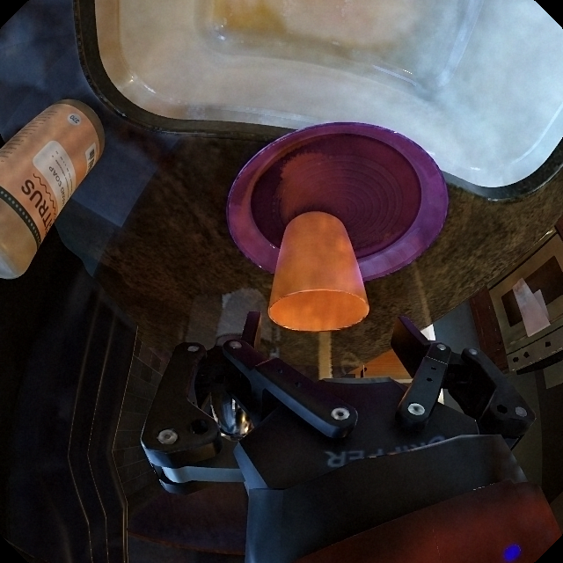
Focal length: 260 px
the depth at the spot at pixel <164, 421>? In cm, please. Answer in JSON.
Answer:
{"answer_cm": 6.4}
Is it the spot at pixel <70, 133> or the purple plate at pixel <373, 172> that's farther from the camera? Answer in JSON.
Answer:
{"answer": "purple plate at pixel <373, 172>"}
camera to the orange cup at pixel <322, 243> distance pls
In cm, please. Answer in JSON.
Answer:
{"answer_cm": 18.7}
